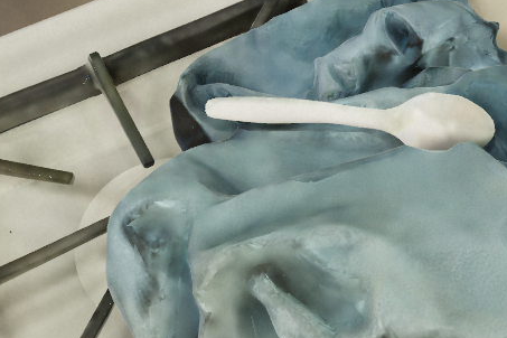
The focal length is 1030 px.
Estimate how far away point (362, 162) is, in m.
0.462
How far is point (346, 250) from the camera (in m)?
0.418
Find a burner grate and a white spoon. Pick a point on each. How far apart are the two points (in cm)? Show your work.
Burner grate: at (140, 62), depth ≈ 60.0 cm
White spoon: at (430, 120), depth ≈ 49.5 cm
Gap in the image plane ≈ 16.7 cm
Depth gap = 60.0 − 49.5 = 10.5 cm
Total distance = √(gap in the image plane² + depth gap²) = √(16.7² + 10.5²) = 19.7 cm
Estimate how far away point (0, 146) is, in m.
0.575
